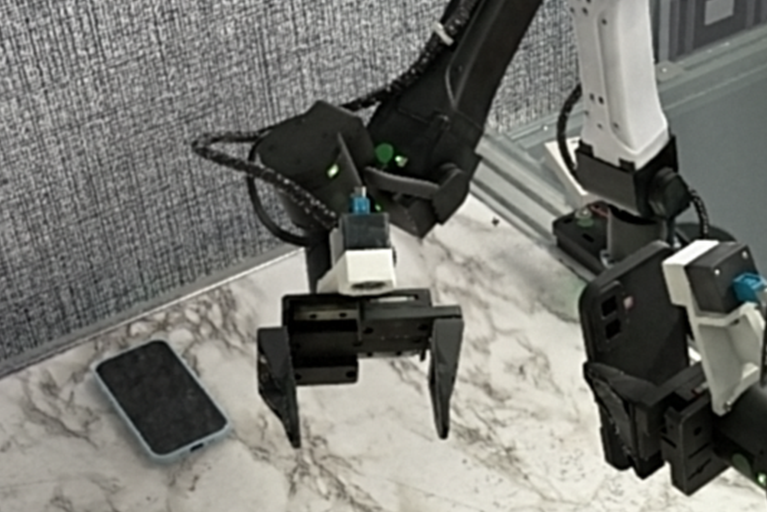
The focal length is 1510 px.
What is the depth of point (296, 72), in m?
1.481
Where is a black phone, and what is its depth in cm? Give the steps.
Location: (160, 393)
Edges: (128, 419), (191, 374)
Apparent size = √((191 - 128)² + (419 - 374)²) = 77 px
Actual size ≈ 7.2 cm
Distance from the camera = focal length · actual size / apparent size = 1510 · 7.2 / 77 = 141.2 cm
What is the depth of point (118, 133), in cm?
140.0
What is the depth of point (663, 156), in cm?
132.0
